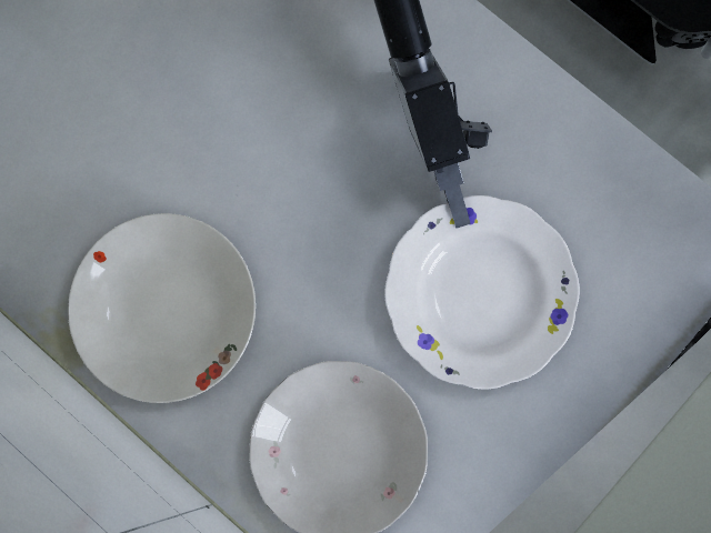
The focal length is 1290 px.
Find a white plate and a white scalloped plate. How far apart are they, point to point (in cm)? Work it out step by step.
White plate: pixel (309, 473), depth ≈ 137.7 cm
White scalloped plate: pixel (453, 302), depth ≈ 137.7 cm
Offset across the image ≈ 23.8 cm
Depth offset = 137.7 − 137.7 = 0.0 cm
Distance = √(offset across the image² + depth offset²) = √(23.8² + 0.0²) = 23.8 cm
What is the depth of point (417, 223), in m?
1.360
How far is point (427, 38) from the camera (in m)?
1.278
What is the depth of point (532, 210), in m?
1.359
